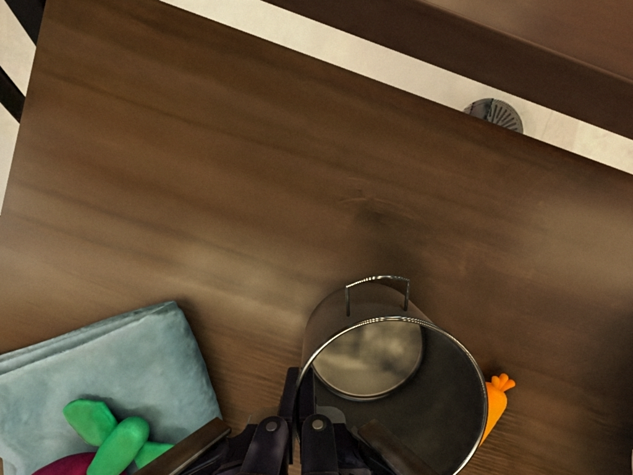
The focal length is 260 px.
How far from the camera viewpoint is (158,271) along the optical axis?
187 mm

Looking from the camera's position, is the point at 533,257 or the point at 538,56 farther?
the point at 533,257

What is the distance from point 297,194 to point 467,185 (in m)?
0.118

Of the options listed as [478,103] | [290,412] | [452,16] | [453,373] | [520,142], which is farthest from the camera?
[478,103]

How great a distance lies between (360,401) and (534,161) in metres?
0.210

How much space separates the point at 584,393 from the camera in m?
0.197

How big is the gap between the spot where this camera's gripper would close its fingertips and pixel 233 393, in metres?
0.083

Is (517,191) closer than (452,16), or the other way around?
(452,16)

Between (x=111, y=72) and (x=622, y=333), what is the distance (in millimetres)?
402

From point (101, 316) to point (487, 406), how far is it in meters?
0.248

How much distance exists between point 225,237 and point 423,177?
0.144m

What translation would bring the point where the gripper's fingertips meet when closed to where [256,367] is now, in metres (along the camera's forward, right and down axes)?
(0.050, -0.036, 0.015)

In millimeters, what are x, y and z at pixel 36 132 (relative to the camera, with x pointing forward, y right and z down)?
(177, -189, -71)

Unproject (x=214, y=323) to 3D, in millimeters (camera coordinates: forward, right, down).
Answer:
(191, -75, 63)

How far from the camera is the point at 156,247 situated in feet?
0.608

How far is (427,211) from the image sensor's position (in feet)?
0.599

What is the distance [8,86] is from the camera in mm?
166

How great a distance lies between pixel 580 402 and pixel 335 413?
0.706 ft

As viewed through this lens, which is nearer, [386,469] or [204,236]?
[386,469]

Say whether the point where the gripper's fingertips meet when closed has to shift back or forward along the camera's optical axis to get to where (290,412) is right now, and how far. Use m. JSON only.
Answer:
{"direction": "back", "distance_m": 0.035}

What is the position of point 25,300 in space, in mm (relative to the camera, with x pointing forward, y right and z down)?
(190, -211, 45)

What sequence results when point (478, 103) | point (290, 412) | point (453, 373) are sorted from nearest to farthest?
point (290, 412) → point (453, 373) → point (478, 103)

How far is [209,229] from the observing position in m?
0.184

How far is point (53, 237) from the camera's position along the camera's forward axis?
18.5 cm

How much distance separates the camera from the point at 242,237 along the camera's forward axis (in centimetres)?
18.5

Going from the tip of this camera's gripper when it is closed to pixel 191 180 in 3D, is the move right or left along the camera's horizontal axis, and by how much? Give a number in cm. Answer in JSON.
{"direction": "left", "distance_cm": 7.7}

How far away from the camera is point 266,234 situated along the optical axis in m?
0.184
